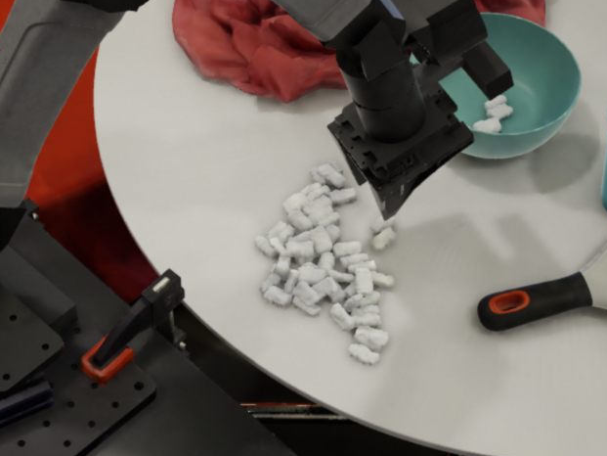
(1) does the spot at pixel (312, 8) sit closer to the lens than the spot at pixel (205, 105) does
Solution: yes
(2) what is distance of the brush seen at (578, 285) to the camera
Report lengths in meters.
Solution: 1.40
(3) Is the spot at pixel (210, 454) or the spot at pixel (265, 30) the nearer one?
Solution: spot at pixel (210, 454)
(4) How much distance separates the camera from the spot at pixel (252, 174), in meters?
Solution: 1.51
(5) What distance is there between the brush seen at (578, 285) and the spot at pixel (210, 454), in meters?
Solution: 0.39
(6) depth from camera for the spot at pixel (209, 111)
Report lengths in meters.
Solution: 1.56
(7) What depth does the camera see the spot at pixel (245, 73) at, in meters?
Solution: 1.57
